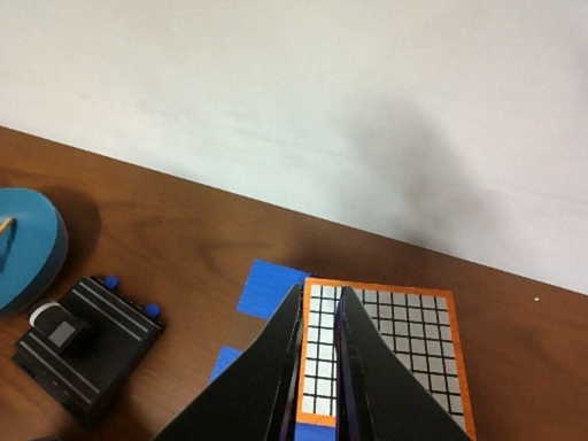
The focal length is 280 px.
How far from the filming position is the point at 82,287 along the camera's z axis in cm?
36.3

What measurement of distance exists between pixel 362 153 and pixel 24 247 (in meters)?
0.49

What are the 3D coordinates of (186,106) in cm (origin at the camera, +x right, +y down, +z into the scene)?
(-12.1, -12.9, 32.0)

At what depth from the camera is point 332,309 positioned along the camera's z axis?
0.784 feet

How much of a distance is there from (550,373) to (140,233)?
550 millimetres

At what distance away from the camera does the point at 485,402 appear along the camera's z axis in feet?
1.01

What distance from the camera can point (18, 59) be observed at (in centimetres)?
35.4

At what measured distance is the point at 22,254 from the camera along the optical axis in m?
0.41

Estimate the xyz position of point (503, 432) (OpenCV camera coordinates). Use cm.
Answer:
(21.8, 22.0, 29.4)

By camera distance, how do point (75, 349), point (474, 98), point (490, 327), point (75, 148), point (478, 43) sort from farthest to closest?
1. point (75, 148)
2. point (490, 327)
3. point (75, 349)
4. point (474, 98)
5. point (478, 43)

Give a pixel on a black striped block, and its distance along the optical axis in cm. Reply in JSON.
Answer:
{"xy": [97, 364], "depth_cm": 31.6}

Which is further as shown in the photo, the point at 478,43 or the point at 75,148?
the point at 75,148

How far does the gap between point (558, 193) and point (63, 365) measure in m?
0.53

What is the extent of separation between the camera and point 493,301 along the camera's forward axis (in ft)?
1.18

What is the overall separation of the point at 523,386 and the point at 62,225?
0.60 meters

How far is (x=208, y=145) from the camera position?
1.212 ft

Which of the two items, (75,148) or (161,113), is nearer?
(161,113)

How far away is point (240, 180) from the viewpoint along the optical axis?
16.42 inches
